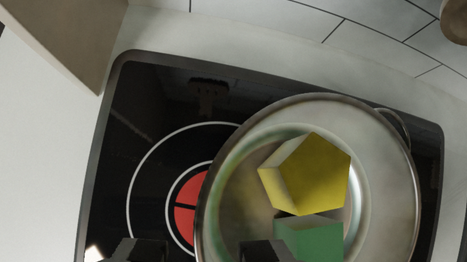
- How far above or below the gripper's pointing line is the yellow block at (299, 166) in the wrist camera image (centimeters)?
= up by 2.5
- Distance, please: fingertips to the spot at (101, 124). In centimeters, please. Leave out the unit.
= 10.6
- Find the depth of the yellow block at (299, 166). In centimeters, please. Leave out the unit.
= 11.7
